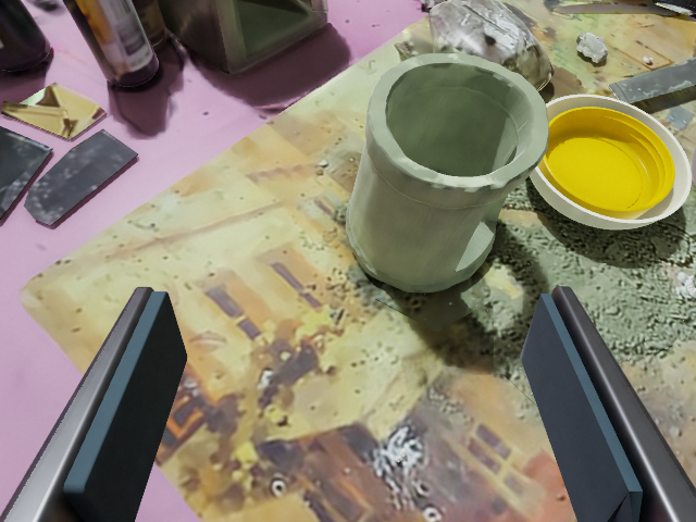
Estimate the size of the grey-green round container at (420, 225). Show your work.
True span ≈ 10.1 cm
Edges: (383, 281), (487, 61)
Apparent span = √((487 - 383)² + (281 - 61)²) = 243 px
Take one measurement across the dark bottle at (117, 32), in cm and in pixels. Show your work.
True span ≈ 3.0 cm
Edges: (90, 48), (141, 20)
Apparent span = √((141 - 90)² + (48 - 20)²) = 58 px
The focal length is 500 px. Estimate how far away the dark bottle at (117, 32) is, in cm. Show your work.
Depth = focal length · true span / apparent span = 500 · 3.0 / 58 = 25.9 cm
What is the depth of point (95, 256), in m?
0.231
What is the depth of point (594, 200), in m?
0.253
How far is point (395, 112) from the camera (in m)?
0.204
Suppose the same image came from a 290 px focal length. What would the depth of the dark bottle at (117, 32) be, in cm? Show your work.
Depth = focal length · true span / apparent span = 290 · 3.0 / 58 = 15.0 cm
